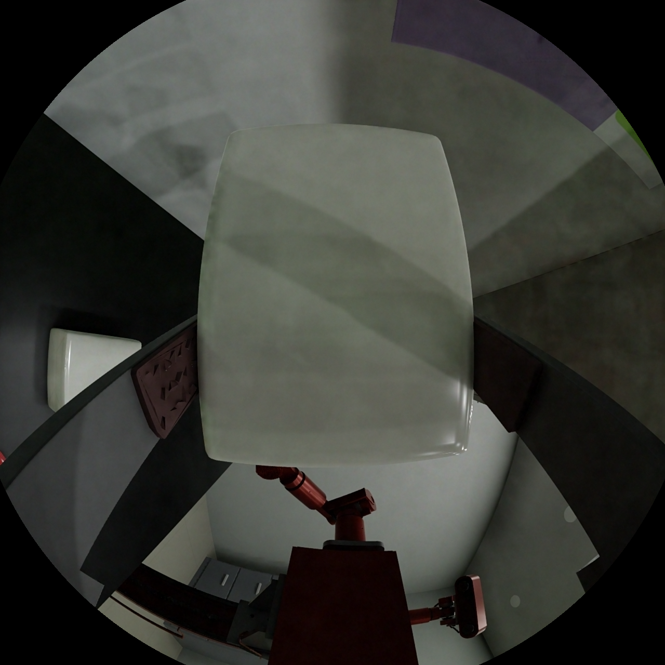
How much greater is the camera distance to pixel x=341, y=547 than to pixel x=252, y=369? Roughly is fine.
35 centimetres
Tell me the distance from the viewpoint to the white rounded block @ x=362, y=317. Roughly is fine.
7 centimetres
How far away does pixel x=388, y=224 sit from the point where this was shot? Roughly is fine.
7 centimetres
What distance is pixel x=363, y=200 from the camera at? Roughly is fine.
7 centimetres
